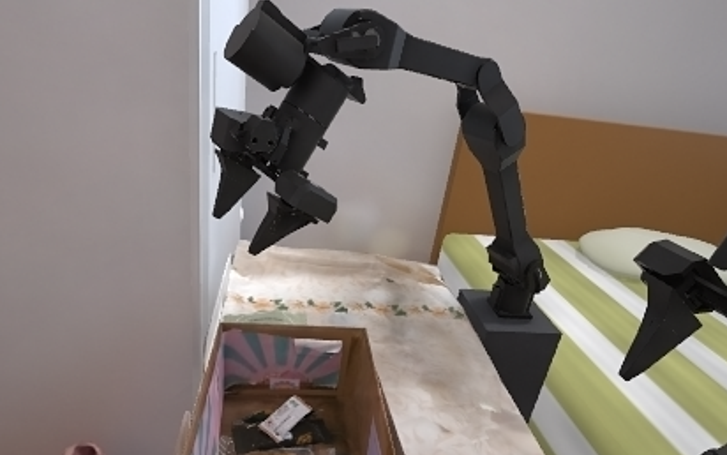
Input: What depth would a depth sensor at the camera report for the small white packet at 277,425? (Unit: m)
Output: 0.457
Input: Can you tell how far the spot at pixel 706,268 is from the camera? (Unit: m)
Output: 0.335
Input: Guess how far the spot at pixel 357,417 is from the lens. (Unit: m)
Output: 0.538
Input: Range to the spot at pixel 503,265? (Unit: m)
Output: 0.786
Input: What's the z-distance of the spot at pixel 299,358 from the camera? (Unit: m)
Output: 0.537
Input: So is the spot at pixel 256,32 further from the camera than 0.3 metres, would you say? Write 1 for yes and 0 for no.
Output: 1
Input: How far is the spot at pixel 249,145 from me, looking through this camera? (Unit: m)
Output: 0.432
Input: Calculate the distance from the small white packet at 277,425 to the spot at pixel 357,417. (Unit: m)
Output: 0.116
